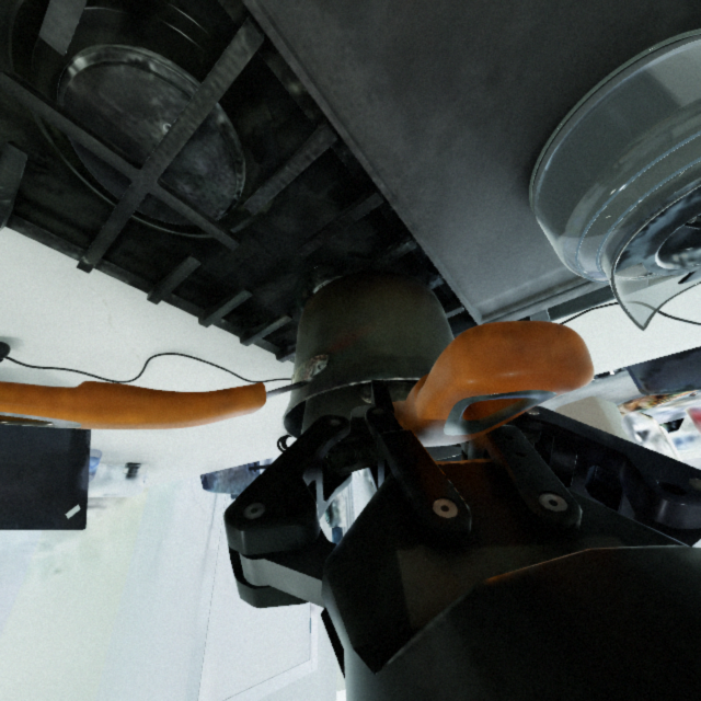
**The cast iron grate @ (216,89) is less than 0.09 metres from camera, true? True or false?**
false

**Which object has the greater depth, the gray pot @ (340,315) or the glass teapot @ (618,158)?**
the gray pot

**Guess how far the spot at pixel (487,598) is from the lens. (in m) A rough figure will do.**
0.04 metres

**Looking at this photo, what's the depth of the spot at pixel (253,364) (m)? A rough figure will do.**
0.51 metres

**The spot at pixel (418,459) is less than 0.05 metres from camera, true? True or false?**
false

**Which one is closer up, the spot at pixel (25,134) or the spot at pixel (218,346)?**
the spot at pixel (25,134)

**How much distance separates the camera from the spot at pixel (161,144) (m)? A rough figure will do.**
0.20 metres

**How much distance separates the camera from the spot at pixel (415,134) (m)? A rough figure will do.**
0.20 metres

